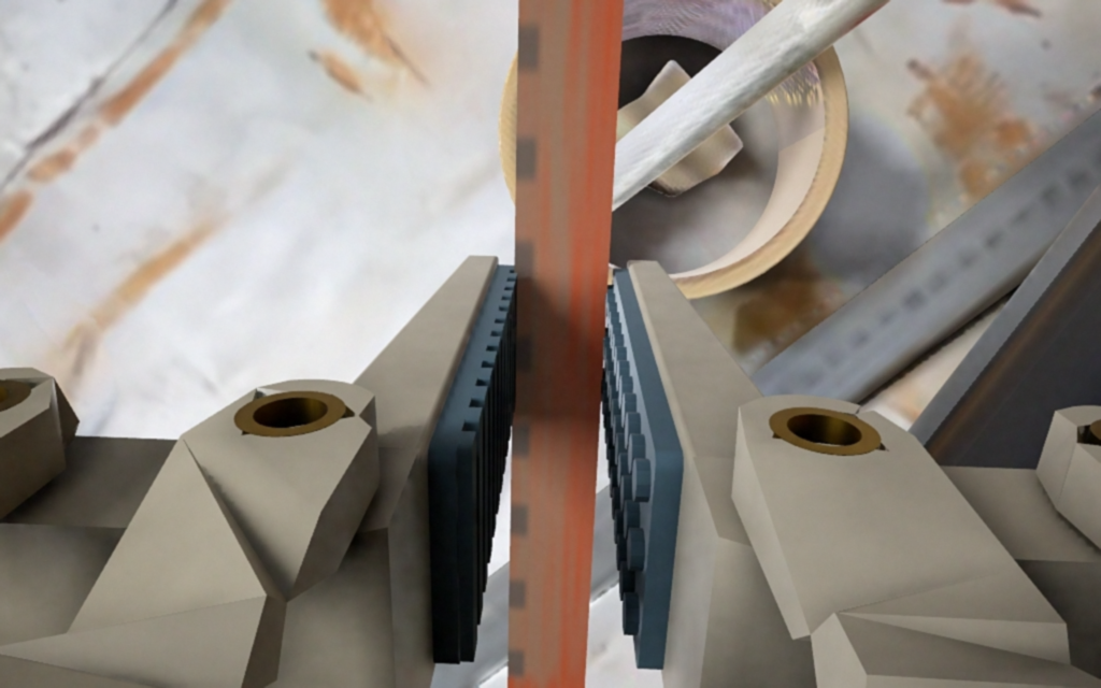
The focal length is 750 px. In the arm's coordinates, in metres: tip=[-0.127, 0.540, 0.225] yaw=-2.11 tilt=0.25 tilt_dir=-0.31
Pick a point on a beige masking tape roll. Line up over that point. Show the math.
Beige masking tape roll: at (813, 142)
Spot straight below the gripper: (585, 296)
Gap right in the image ~ 0.058 m
Gap up in the image ~ 0.043 m
Image right, in the arm's axes = (cos(yaw), sin(yaw)) = (cos(-2.11), sin(-2.11)) = (-0.513, -0.858)
Image up, in the arm's axes = (-sin(yaw), cos(yaw)) = (0.858, -0.513)
Move = gap right * image right + gap up * image up = 0.058 * (-0.513, -0.858) + 0.043 * (0.858, -0.513) = (0.007, -0.072) m
Target = tip + move = (-0.127, 0.540) + (0.007, -0.072) = (-0.120, 0.468) m
Length of the move = sqrt(0.007**2 + (-0.072)**2) = 0.072 m
Lined up before moving (within 0.02 m)? 0.072 >= 0.02, so no
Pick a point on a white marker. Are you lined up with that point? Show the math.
White marker: at (658, 148)
Spot straight below the gripper: (585, 296)
Gap right in the image ~ 0.018 m
Gap up in the image ~ 0.041 m
Image right, in the arm's axes = (cos(yaw), sin(yaw)) = (cos(-2.11), sin(-2.11)) = (-0.513, -0.858)
Image up, in the arm's axes = (-sin(yaw), cos(yaw)) = (0.858, -0.513)
Move = gap right * image right + gap up * image up = 0.018 * (-0.513, -0.858) + 0.041 * (0.858, -0.513) = (0.026, -0.036) m
Target = tip + move = (-0.127, 0.540) + (0.026, -0.036) = (-0.101, 0.504) m
Length of the move = sqrt(0.026**2 + (-0.036)**2) = 0.044 m
Lined up (within 0.02 m)? 0.044 >= 0.02, so no
